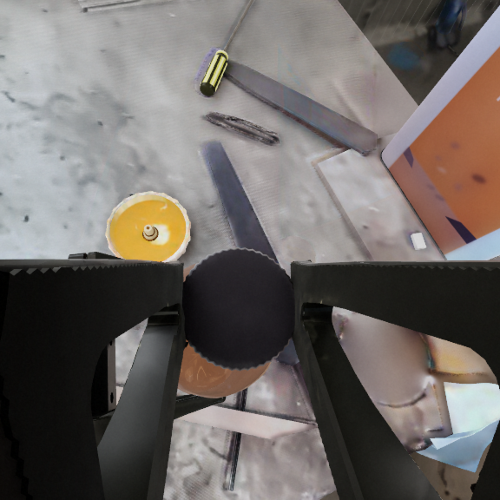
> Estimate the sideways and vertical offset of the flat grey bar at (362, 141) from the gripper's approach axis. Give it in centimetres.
19.6 cm right, 4.1 cm up
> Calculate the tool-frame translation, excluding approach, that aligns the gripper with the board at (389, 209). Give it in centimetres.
21.6 cm right, 4.1 cm down
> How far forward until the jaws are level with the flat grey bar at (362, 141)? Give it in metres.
roughly 0.377 m
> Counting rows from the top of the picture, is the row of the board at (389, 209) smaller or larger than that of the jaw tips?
smaller
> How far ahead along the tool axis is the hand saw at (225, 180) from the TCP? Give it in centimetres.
roughly 35.9 cm
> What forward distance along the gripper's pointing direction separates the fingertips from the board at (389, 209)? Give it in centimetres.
roughly 32.0 cm
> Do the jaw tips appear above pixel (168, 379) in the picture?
yes
